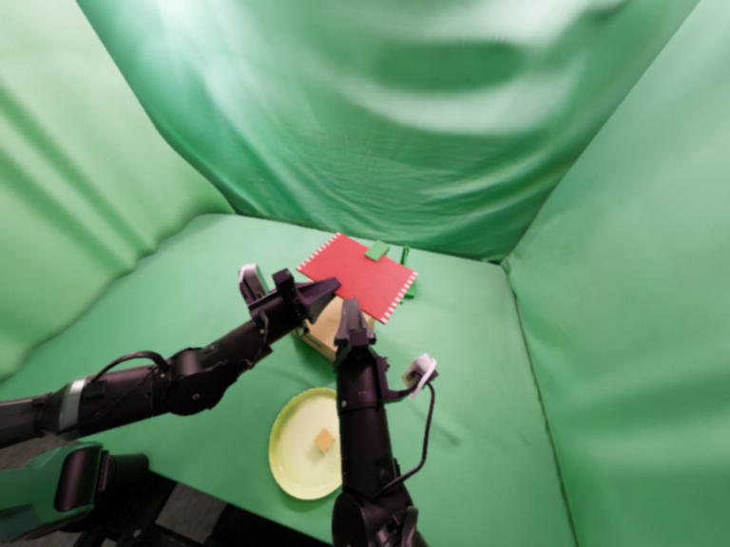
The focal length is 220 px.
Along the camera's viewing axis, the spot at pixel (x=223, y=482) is forty-three centimetres out.
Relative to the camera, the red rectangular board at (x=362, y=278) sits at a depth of thirty-eight centimetres.
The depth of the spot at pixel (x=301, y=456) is forty-six centimetres.
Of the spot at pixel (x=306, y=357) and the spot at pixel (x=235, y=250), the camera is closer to the spot at pixel (x=306, y=357).
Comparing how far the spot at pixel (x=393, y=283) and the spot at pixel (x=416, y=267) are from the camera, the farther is the spot at pixel (x=416, y=267).
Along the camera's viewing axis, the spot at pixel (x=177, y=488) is ninety-six centimetres out.
